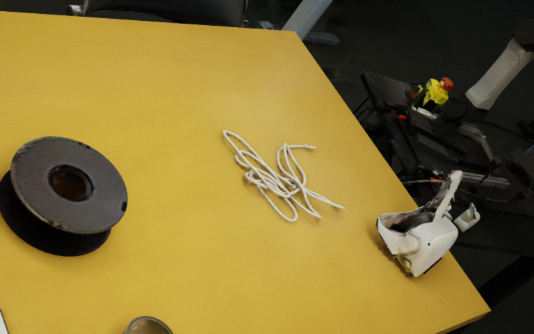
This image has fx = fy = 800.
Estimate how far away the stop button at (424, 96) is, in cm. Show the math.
Physical size ≈ 10.5 cm
Edge pixels: (411, 98), (447, 94)
Size in pixels = sqrt((447 - 411)^2 + (98 - 94)^2) = 36 px
Depth = focal length * physical size / size in pixels = 800 * 10.5 / 36 = 233.3 cm
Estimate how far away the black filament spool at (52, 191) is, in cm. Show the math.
Physical size ≈ 18.6 cm
Edge pixels: (10, 169), (115, 225)
Size in pixels = sqrt((115 - 10)^2 + (225 - 169)^2) = 119 px
Depth = focal length * physical size / size in pixels = 800 * 18.6 / 119 = 125.0 cm
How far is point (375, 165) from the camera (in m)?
2.006
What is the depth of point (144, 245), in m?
1.405
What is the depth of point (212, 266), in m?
1.463
